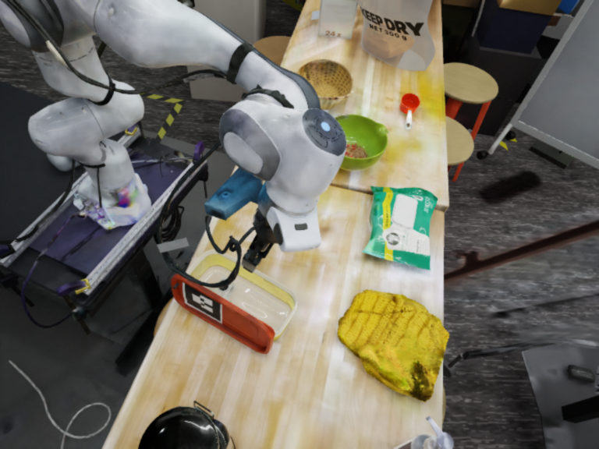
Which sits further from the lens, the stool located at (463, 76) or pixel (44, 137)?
stool located at (463, 76)

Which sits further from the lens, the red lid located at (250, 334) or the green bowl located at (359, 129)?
green bowl

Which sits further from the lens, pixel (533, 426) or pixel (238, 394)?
pixel (533, 426)

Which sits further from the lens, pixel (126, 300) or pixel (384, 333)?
pixel (126, 300)

